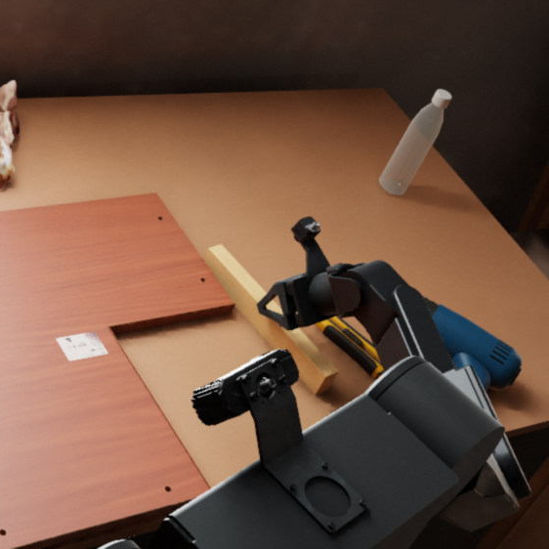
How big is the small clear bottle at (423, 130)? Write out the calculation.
Real size ≈ 20.1 cm
Endpoints: (387, 192), (446, 91)
Size in the image = √((446 - 387)² + (192 - 91)²) = 117 px
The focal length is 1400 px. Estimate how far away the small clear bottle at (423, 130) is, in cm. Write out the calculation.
Depth = focal length × real size / size in the image = 1400 × 20.1 / 117 = 240.5 cm
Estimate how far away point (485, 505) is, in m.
1.47
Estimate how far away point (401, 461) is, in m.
1.17
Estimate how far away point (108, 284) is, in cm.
190.5
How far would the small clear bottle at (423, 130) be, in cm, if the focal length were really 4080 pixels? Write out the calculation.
Depth = focal length × real size / size in the image = 4080 × 20.1 / 117 = 700.9 cm
